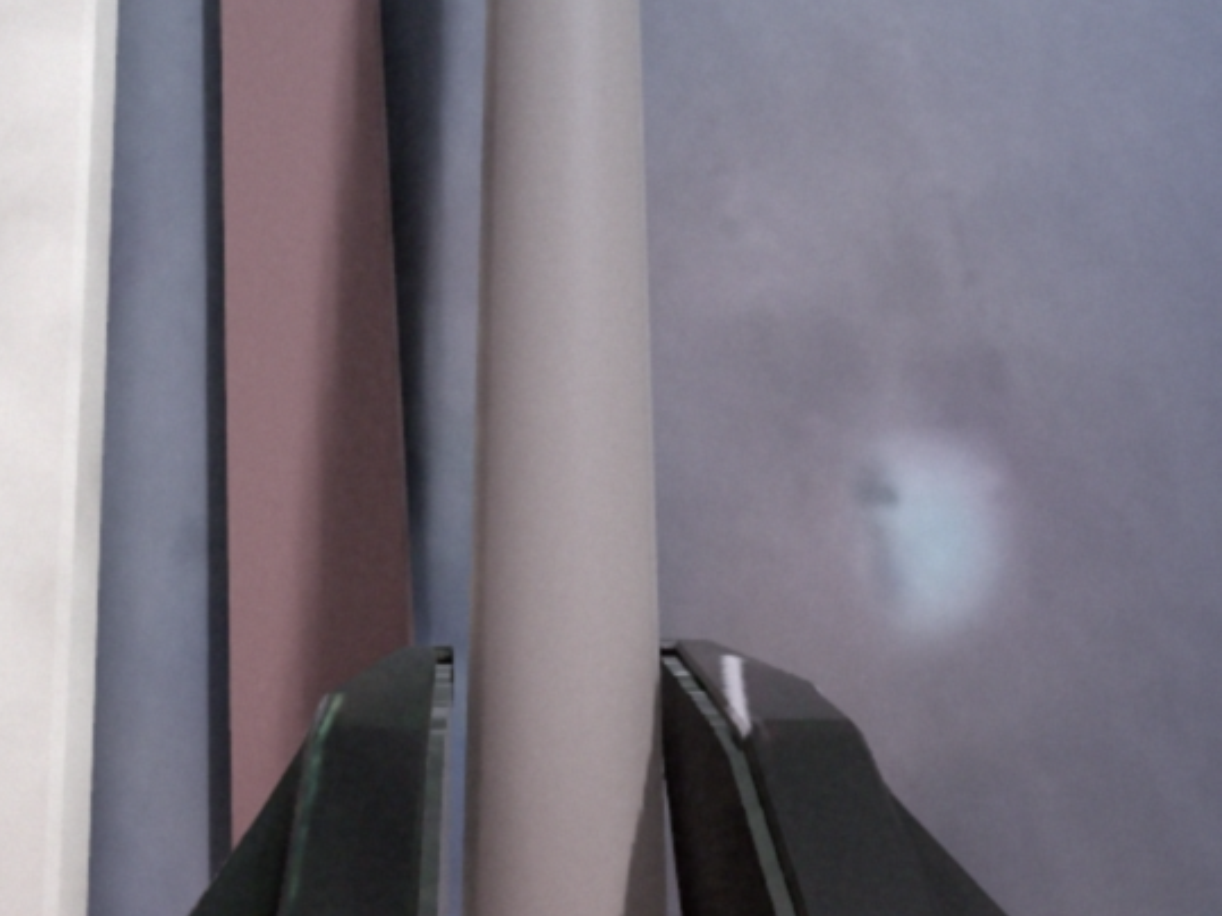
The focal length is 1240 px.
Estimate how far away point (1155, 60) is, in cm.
18.4
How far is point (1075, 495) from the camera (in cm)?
16.3
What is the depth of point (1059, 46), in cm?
18.7
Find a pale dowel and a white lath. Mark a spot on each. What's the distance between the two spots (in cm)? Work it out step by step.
Pale dowel: pixel (549, 905), depth ≈ 9.0 cm
White lath: pixel (30, 209), depth ≈ 18.0 cm
Gap in the image plane ≈ 10.0 cm
Depth gap = 18.0 - 9.0 = 9.0 cm
Distance = √(gap in the image plane² + depth gap²) = √(10.0² + 9.0²) = 13.5 cm
